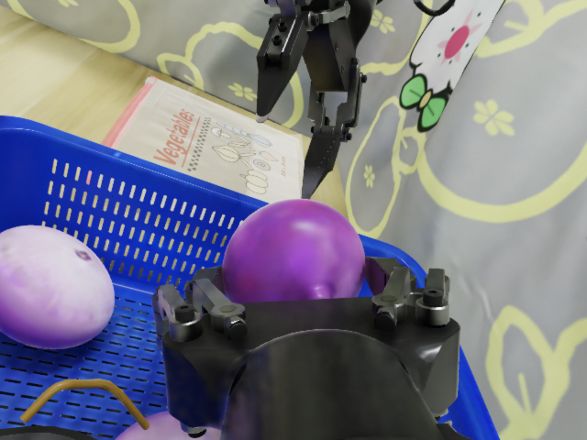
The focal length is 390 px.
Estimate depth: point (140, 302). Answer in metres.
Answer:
Depth: 0.304 m.
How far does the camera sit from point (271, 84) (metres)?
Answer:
I'd estimate 0.207 m.
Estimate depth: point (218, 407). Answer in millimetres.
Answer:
103 mm or so.
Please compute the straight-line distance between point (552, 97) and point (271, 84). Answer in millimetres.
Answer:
It comes to 231 mm.
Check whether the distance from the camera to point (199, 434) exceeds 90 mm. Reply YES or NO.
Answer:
YES
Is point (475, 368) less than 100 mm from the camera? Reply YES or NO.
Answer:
NO
